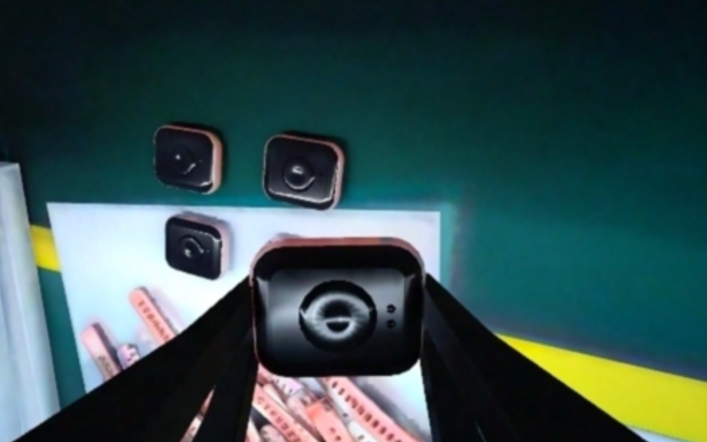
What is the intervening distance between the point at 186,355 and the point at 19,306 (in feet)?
1.082

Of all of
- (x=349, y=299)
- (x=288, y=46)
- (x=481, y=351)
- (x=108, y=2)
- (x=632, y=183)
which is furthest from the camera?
(x=108, y=2)

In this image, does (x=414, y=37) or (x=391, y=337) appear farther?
(x=414, y=37)

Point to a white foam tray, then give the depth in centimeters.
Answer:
[23,357], 31.3 centimeters

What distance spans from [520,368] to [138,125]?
10.02 inches

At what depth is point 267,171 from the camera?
20.9 cm

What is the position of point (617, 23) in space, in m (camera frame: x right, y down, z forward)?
(0.106, -0.079, 0.153)

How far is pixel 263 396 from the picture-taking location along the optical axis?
0.252 metres

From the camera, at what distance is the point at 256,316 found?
0.325 feet

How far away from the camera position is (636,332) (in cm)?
18.3

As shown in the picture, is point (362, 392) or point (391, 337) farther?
point (362, 392)

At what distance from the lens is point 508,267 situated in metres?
0.193

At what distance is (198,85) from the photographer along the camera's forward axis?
0.724 feet

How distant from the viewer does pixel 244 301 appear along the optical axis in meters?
0.091

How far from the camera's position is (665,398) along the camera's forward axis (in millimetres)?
187

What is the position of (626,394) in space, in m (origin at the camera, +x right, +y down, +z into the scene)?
(0.128, 0.080, 0.192)

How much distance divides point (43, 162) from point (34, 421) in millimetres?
213

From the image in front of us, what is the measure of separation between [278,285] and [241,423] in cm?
3.2
